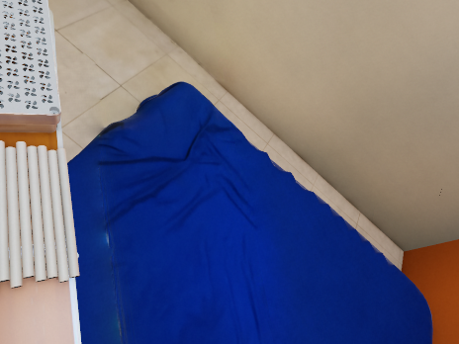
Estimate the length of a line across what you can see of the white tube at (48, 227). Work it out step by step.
Physical span ≈ 25.0 cm
Edges: (42, 145), (52, 278)
Span in the image = √((52 − 42)² + (278 − 145)²) = 133 px
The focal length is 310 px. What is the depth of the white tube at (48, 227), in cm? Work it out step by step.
Depth = focal length × physical span ÷ span in the image = 310 × 25.0 ÷ 133 = 58.3 cm
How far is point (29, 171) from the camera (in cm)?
57.2
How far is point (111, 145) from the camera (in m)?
1.14
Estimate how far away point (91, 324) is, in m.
0.88
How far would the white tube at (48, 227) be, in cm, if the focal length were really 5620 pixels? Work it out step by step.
Depth = focal length × physical span ÷ span in the image = 5620 × 25.0 ÷ 133 = 1056.4 cm
